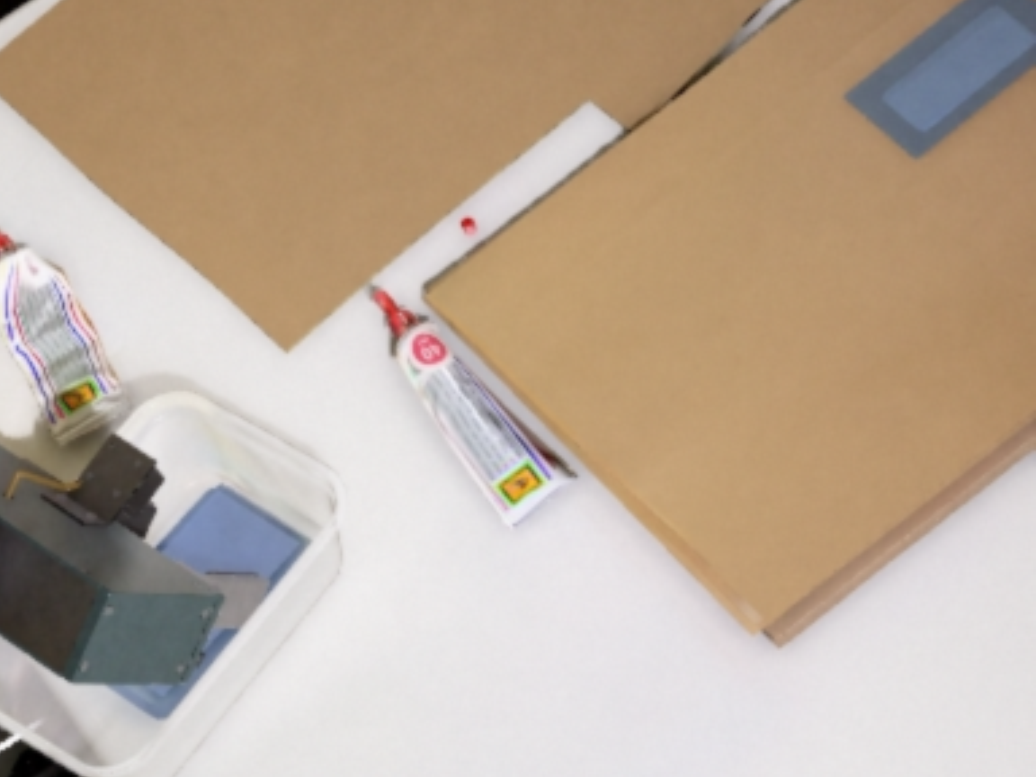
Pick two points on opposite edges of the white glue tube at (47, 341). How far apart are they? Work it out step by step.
Real span ≈ 4.0 cm
Opposite edges: (13, 360), (89, 320)
Span in the image = √((89 − 13)² + (360 − 320)²) = 86 px
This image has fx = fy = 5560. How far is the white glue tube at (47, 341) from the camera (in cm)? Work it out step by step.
Depth = focal length × real span ÷ span in the image = 5560 × 4.0 ÷ 86 = 258.6 cm
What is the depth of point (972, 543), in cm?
240.6
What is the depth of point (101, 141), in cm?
266.8
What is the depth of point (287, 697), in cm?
246.4
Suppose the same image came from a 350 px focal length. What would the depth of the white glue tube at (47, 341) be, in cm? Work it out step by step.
Depth = focal length × real span ÷ span in the image = 350 × 4.0 ÷ 86 = 16.3 cm
